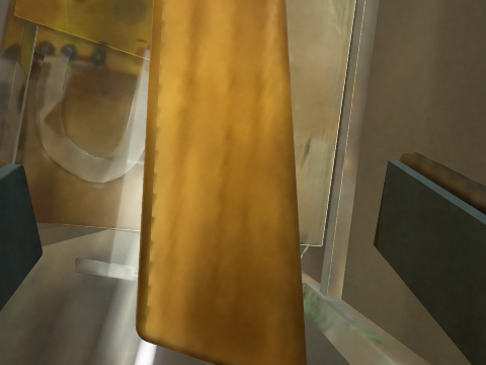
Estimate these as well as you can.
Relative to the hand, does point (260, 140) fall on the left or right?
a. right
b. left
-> a
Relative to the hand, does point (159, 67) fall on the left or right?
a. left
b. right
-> a
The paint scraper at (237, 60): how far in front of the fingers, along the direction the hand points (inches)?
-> 0.7 inches.
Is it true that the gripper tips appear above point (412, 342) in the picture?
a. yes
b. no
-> a
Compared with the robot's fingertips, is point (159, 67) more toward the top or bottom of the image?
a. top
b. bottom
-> a
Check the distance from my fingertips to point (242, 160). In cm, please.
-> 1.4 centimeters.
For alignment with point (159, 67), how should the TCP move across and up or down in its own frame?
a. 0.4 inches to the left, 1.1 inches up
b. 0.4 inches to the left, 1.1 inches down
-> a
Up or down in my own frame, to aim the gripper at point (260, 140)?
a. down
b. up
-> b
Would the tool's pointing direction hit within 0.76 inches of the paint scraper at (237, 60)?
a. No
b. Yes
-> a
